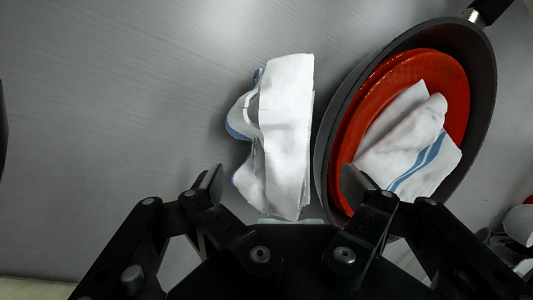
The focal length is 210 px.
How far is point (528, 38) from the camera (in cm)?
38.5
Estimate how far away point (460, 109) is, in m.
0.32
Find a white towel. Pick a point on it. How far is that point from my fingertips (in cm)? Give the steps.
Where the fingertips would meet: at (280, 166), depth ≈ 16.5 cm
White towel: at (286, 182), depth ≈ 18.2 cm
Forward = object depth − fingertip depth = 18.2 − 16.5 = 1.7 cm
Right of the fingertips ≈ 0.7 cm
Down from the fingertips ≈ 1.5 cm
Total distance = √(forward² + right² + down²) = √(1.7² + 0.7² + 1.5²) = 2.4 cm
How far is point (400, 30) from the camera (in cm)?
27.0
